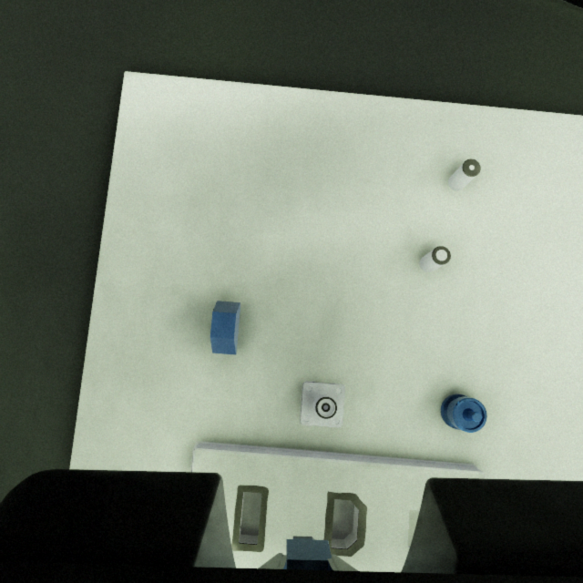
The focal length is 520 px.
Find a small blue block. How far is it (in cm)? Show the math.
Pixel: (224, 320)
Opposite edges: (222, 354), (227, 301)
Size in the image = √((227 - 222)² + (354 - 301)²) = 53 px
Actual size ≈ 2.1 cm
Distance = focal length · actual size / size in the image = 520 · 2.1 / 53 = 20.6 cm
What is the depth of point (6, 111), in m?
0.239
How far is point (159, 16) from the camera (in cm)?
24.7
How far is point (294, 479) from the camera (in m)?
0.206
